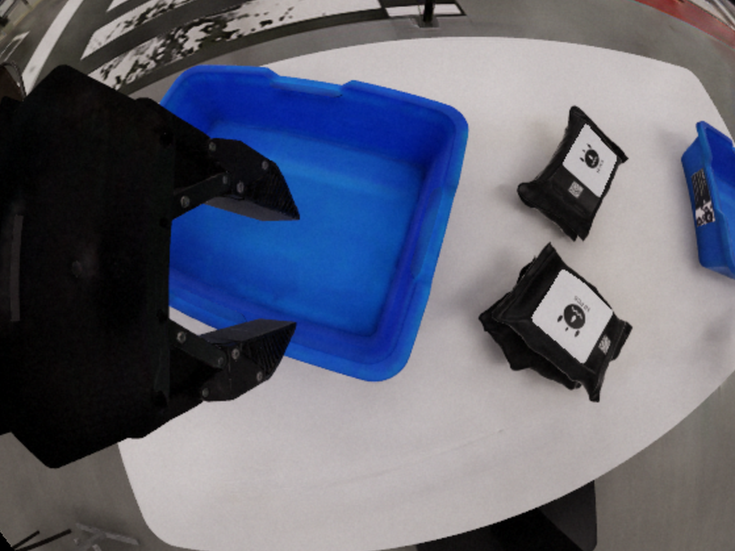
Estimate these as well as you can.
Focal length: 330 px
Prompt: distance from camera to point (593, 49)? Round it.
Response: 37cm

Prompt: What depth would a depth sensor at the camera report for the black packet located at (587, 147)? Round it.
Response: 26cm

Prompt: Along the viewing direction, how far away is point (634, 374)? Round it.
Response: 28cm

